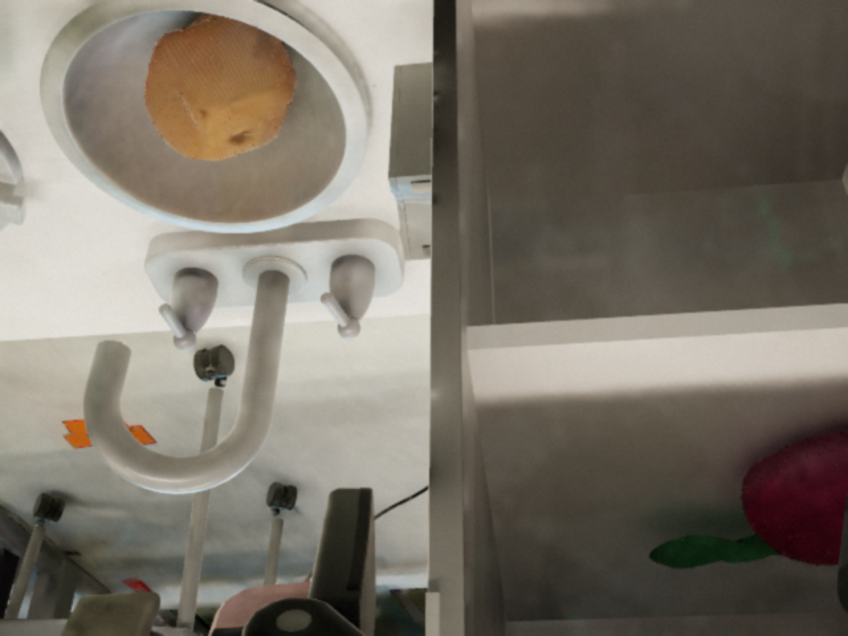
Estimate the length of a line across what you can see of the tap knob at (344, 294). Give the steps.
True size: about 2.5 cm
Edges: (330, 289), (370, 303)
Apparent size = sqrt((370 - 330)^2 + (303 - 289)^2) = 42 px
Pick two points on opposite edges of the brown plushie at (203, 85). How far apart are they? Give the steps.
True size: about 7.3 cm
Edges: (147, 73), (290, 106)
Apparent size = sqrt((290 - 147)^2 + (106 - 73)^2) = 147 px
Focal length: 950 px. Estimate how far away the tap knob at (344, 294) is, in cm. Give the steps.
Distance from the camera = focal length * true size / apparent size = 950 * 2.5 / 42 = 56.5 cm
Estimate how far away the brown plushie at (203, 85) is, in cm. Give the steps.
Distance from the camera = focal length * true size / apparent size = 950 * 7.3 / 147 = 47.2 cm
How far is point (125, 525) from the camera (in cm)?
198.2
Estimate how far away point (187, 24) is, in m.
0.51
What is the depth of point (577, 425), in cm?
33.5
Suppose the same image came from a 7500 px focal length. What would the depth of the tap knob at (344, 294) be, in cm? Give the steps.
Distance from the camera = focal length * true size / apparent size = 7500 * 2.5 / 42 = 446.4 cm
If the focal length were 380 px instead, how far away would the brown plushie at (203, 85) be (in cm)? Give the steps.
Distance from the camera = focal length * true size / apparent size = 380 * 7.3 / 147 = 18.9 cm
